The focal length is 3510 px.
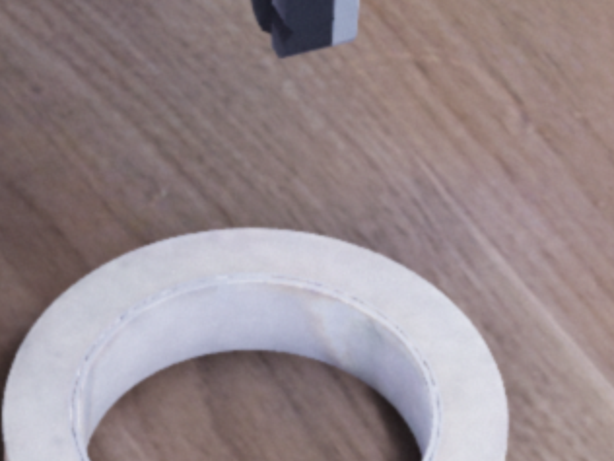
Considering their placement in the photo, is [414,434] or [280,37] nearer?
[280,37]

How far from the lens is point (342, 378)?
32.70 inches

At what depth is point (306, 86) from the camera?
899 millimetres

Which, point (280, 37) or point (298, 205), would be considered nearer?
point (280, 37)

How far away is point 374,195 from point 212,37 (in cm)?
6.9

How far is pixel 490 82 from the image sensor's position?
902 mm

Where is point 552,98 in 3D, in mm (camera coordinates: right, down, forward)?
(63, -34, 899)

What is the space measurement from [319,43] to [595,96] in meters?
0.26

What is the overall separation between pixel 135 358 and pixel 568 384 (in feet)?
0.34

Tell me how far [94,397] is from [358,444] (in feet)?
0.20

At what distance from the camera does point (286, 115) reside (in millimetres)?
891

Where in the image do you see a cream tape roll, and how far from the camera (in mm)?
(148, 312), 813 mm

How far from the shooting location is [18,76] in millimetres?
898

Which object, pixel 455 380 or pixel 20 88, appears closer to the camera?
pixel 455 380

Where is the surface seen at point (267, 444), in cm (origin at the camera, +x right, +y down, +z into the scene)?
(-0.9, 5.0, 81.6)

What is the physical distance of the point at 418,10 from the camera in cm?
92.0

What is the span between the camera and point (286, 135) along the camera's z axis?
34.90 inches

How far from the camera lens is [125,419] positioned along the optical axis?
0.82 meters
